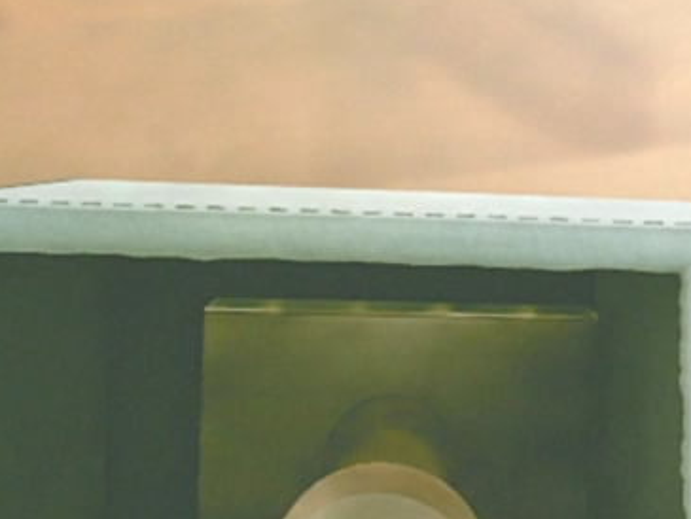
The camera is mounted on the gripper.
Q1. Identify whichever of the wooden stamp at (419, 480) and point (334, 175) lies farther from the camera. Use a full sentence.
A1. Out of the wooden stamp at (419, 480) and point (334, 175), the one further from the camera is point (334, 175).

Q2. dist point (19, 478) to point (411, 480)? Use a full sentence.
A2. The actual distance between point (19, 478) and point (411, 480) is close to 58 mm.

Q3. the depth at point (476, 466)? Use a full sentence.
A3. The z-distance from the camera to point (476, 466) is 200 mm.

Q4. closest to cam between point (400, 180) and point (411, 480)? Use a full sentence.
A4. Between point (400, 180) and point (411, 480), the one closer to the camera is point (411, 480).

